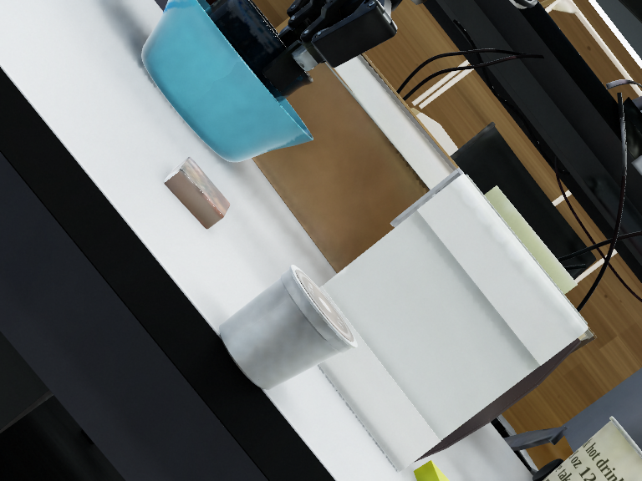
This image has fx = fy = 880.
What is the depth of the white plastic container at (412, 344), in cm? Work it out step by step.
True size ≈ 13.8 cm
Opposite edges: (345, 399), (529, 251)
Apparent size = √((529 - 345)² + (399 - 251)²) = 236 px
Distance from the camera = focal length · true size / apparent size = 880 · 13.8 / 236 = 51.5 cm
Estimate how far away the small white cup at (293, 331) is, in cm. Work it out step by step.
True size ≈ 5.3 cm
Opposite edges: (243, 373), (330, 301)
Apparent size = √((330 - 243)² + (373 - 301)²) = 113 px
Distance from the camera = focal length · true size / apparent size = 880 · 5.3 / 113 = 41.3 cm
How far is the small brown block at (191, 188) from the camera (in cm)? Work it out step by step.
True size ≈ 4.3 cm
Opposite edges: (174, 167), (219, 220)
Apparent size = √((219 - 174)² + (220 - 167)²) = 70 px
Distance from the camera = focal length · true size / apparent size = 880 · 4.3 / 70 = 54.1 cm
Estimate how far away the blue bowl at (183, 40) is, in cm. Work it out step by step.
True size ≈ 13.8 cm
Opposite edges: (160, 18), (269, 151)
Apparent size = √((269 - 160)² + (151 - 18)²) = 172 px
Distance from the camera = focal length · true size / apparent size = 880 · 13.8 / 172 = 70.6 cm
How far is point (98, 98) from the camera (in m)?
0.505
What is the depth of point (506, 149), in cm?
211.6
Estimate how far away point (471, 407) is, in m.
0.508
